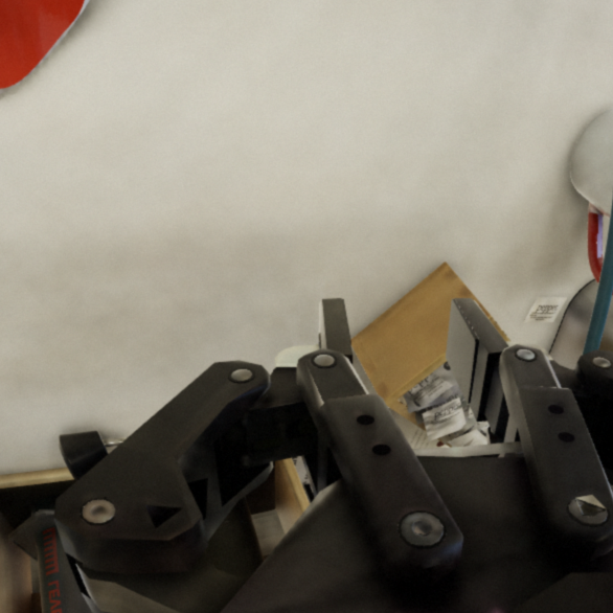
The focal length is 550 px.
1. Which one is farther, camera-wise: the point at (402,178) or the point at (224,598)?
The point at (402,178)
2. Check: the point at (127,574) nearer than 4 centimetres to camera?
No
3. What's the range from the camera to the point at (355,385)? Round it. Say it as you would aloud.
Eleven centimetres
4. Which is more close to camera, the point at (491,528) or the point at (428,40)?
The point at (491,528)
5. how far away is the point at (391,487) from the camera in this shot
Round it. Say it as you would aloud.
Eight centimetres
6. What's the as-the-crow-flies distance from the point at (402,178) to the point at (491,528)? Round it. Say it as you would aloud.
Twenty-seven centimetres
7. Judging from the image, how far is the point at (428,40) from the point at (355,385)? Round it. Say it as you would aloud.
Twenty-three centimetres
